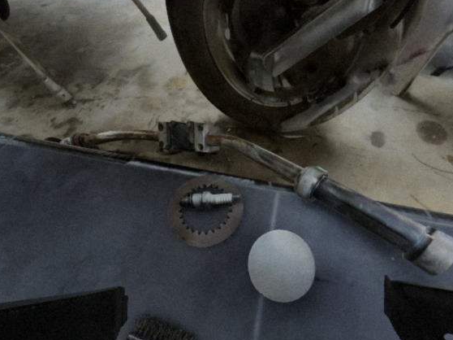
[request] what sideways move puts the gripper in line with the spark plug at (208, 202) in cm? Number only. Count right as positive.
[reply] -5.5
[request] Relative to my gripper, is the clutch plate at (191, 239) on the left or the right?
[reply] left
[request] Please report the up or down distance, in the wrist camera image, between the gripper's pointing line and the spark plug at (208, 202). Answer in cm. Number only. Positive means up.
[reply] +2.2
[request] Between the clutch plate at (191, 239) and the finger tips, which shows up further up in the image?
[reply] the clutch plate at (191, 239)
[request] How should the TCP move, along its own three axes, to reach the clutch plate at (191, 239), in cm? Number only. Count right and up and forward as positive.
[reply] [-7.3, -2.1, +16.1]
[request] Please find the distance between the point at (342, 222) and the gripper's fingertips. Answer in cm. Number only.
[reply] 20.4
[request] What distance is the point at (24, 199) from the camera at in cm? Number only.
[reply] 25.6
